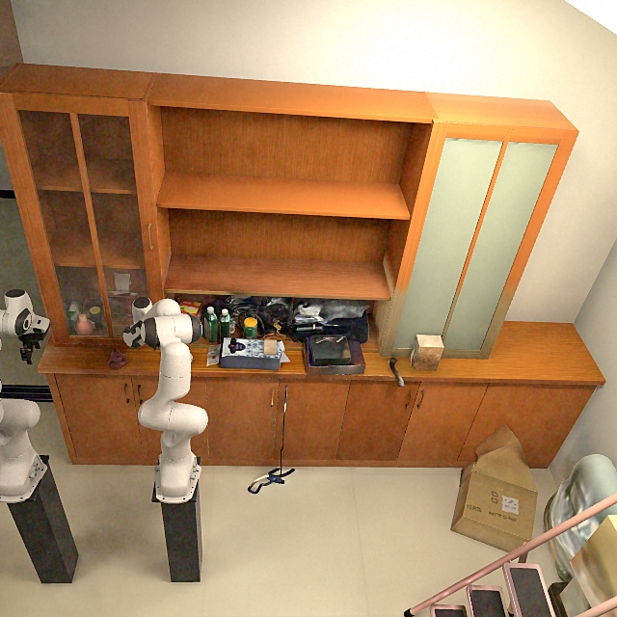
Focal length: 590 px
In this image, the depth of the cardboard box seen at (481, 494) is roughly 323 cm.
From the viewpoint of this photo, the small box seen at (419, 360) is 294 cm away.
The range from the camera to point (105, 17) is 224 cm.
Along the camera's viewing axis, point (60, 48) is 230 cm out.
